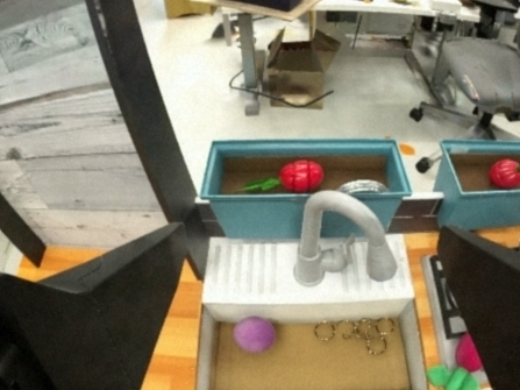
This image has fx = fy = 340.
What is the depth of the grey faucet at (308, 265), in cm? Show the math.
True size ≈ 5.5 cm
Opposite edges: (294, 264), (332, 269)
Size in the image = √((332 − 294)² + (269 − 264)²) = 38 px
Depth = focal length × true size / size in the image = 340 × 5.5 / 38 = 49.2 cm
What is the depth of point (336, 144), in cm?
47.5
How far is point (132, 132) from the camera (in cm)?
29.1
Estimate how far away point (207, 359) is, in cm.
48.4
